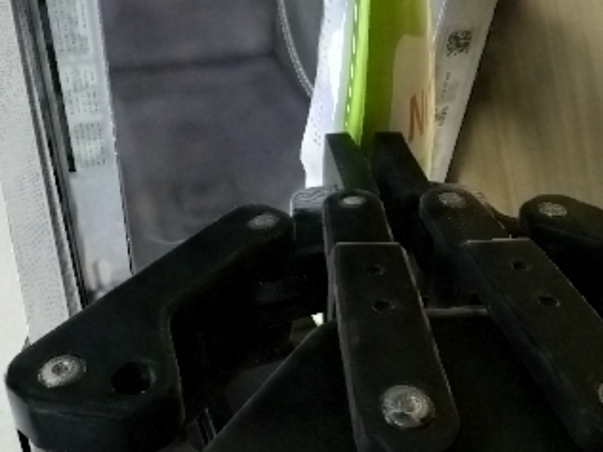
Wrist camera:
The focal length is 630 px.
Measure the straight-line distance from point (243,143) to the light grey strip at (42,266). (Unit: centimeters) 35.1cm
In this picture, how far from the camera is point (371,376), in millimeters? 78mm
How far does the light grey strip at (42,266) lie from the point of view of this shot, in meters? 0.726m
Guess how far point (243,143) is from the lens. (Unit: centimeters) 51.2cm
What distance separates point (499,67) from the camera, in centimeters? 37.6cm
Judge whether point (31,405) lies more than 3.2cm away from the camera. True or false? true
